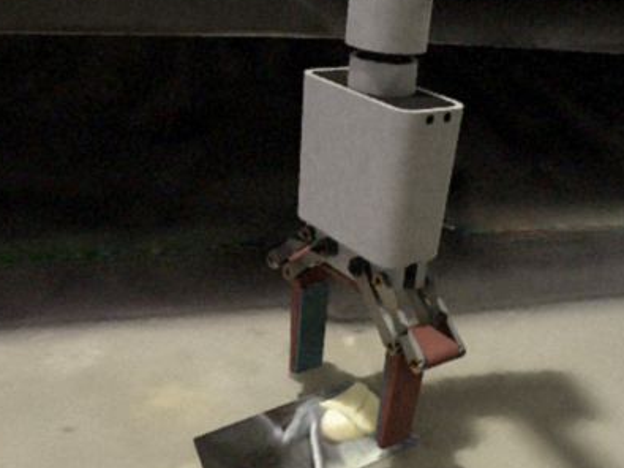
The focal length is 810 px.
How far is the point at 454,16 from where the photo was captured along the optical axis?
56.3 centimetres

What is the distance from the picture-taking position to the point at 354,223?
0.410 meters

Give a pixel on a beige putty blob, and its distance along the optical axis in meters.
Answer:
(365, 408), 0.493 meters

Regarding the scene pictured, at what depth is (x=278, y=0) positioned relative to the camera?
52.5 cm

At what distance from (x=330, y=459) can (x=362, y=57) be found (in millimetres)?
223

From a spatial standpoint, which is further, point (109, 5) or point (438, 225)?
point (109, 5)

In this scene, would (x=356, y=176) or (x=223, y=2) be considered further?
(x=223, y=2)

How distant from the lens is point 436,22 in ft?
1.841

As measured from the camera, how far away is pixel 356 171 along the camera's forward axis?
0.401m

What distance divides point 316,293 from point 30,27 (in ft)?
0.746

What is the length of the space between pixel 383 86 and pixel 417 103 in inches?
0.77

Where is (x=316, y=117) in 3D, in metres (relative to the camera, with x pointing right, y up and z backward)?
(0.003, 0.060, -0.420)

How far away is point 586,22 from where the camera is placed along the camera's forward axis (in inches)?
23.46

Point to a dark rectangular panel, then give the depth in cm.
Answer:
(267,449), 46.6 cm

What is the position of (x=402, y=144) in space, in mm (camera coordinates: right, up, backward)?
(42, 41, -374)

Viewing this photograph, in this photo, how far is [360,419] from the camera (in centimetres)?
48.4

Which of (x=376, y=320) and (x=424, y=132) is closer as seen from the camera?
(x=424, y=132)

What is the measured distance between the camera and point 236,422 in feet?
1.600

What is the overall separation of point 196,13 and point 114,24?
0.050m
